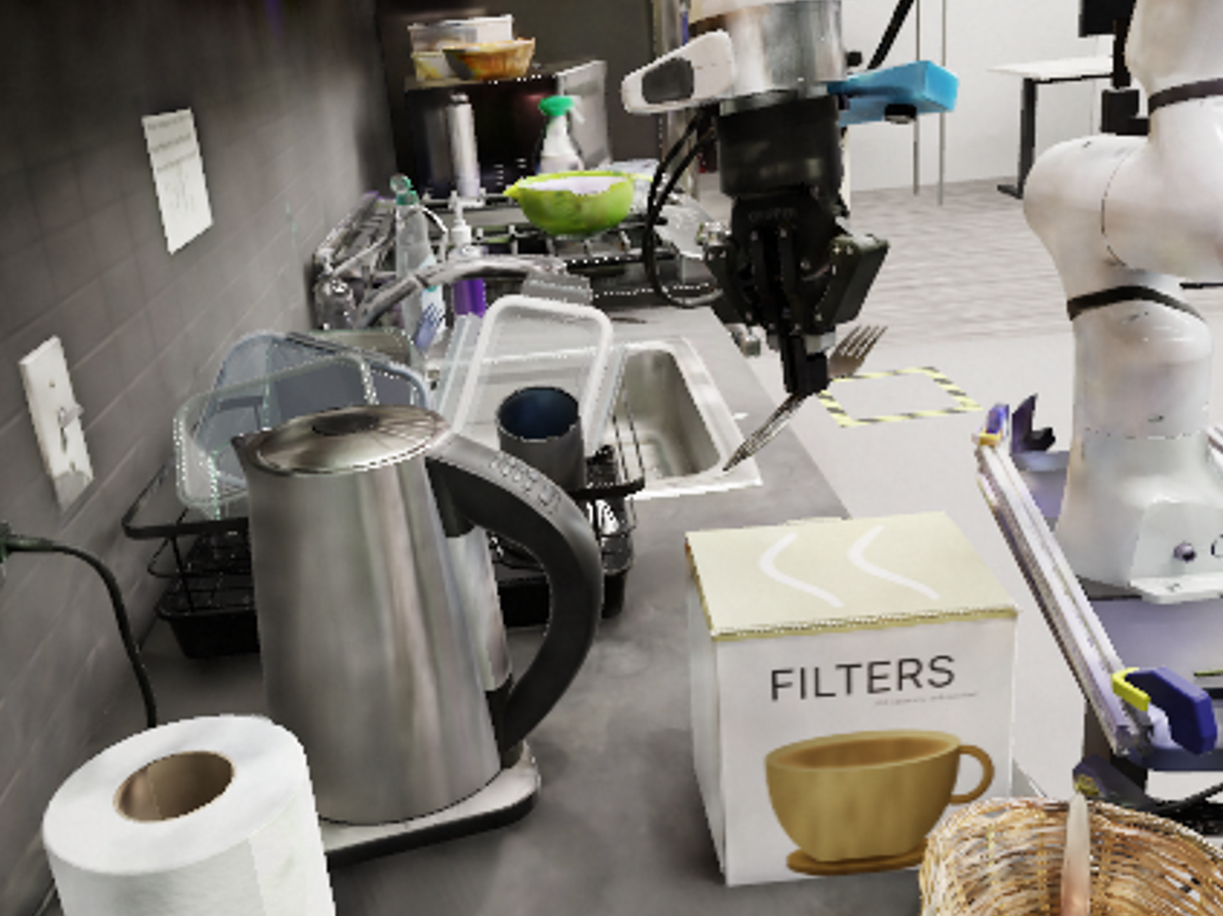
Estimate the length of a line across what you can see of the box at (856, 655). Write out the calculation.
Real size: about 19.3 cm
Edge pixels: (849, 520), (868, 872)
Size in pixels = sqrt((868 - 849)^2 + (872 - 520)^2) = 353 px
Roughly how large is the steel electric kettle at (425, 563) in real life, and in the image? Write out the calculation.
Real size: about 23.9 cm
Edge pixels: (404, 404), (457, 802)
Size in pixels = sqrt((457 - 404)^2 + (802 - 404)^2) = 402 px
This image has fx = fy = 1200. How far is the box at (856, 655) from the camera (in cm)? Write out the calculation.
Depth = focal length * real size / size in pixels = 1200 * 19.3 / 353 = 65.6 cm
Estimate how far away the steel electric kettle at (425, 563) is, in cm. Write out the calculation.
Depth = focal length * real size / size in pixels = 1200 * 23.9 / 402 = 71.3 cm
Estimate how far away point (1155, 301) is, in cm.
104.6
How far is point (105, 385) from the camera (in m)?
0.953
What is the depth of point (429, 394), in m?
1.079
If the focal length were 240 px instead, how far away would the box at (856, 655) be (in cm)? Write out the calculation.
Depth = focal length * real size / size in pixels = 240 * 19.3 / 353 = 13.1 cm
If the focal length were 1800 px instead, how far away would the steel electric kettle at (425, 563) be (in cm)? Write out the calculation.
Depth = focal length * real size / size in pixels = 1800 * 23.9 / 402 = 107.0 cm
